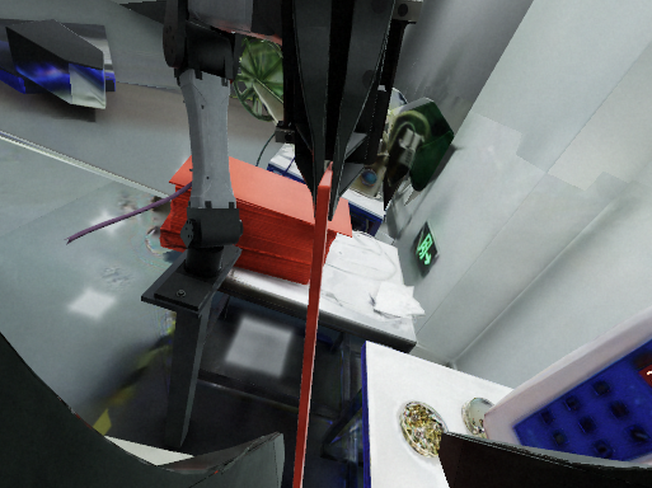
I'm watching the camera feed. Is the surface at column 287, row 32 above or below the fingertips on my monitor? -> above
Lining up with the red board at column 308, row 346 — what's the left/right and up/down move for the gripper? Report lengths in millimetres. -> 20 mm left, 22 mm up
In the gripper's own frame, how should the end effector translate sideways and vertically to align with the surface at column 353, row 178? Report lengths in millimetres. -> 4 mm right, 81 mm up
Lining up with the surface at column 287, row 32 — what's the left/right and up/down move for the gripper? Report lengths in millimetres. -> 37 mm left, 162 mm up
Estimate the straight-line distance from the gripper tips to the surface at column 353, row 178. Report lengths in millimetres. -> 158 mm
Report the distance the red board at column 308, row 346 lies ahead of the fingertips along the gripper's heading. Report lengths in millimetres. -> 19 mm
